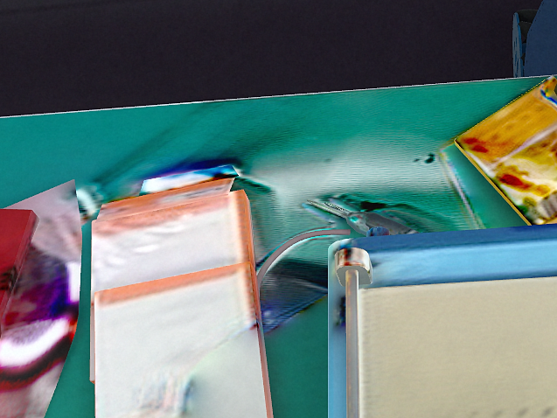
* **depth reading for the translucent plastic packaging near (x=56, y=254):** 54.1 centimetres.
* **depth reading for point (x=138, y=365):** 46.3 centimetres.
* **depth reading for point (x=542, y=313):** 35.1 centimetres.
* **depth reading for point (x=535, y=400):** 33.4 centimetres.
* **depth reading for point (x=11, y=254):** 52.8 centimetres.
